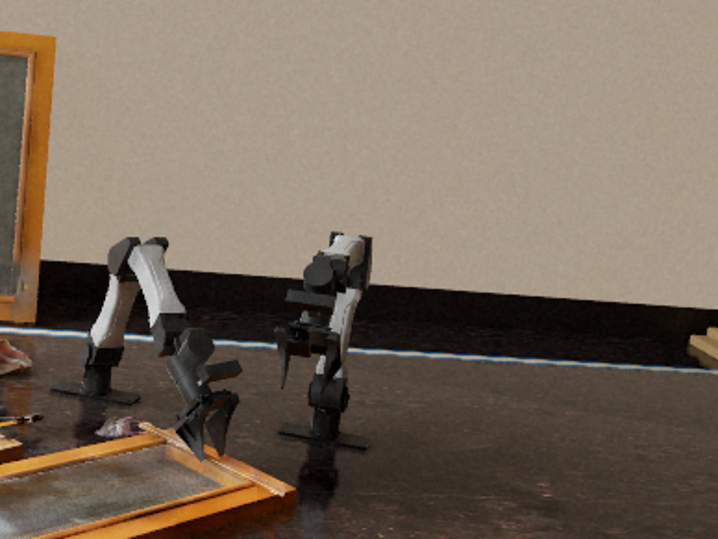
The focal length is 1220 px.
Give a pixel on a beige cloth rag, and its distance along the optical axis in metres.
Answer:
(8, 358), 2.875 metres

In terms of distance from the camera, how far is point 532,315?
12.947 feet

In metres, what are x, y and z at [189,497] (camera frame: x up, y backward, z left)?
(-0.408, -2.179, 0.304)

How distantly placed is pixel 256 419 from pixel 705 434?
115.2 centimetres

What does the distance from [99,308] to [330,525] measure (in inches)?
59.28

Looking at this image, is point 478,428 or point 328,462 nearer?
point 328,462

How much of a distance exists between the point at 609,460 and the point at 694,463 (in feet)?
0.698

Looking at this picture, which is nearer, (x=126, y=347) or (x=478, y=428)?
(x=478, y=428)

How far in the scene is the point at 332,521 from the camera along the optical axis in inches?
89.03

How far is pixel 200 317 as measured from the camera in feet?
11.722

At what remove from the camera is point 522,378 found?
337.8cm

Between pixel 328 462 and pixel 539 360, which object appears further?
pixel 539 360

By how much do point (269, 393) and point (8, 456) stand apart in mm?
807

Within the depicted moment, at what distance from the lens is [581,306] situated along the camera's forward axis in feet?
13.054

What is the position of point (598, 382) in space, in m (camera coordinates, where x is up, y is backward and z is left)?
(-0.315, -3.442, -0.667)

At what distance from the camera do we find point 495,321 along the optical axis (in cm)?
392.1

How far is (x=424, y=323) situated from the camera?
12.661 ft

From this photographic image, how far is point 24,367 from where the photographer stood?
2.849 m
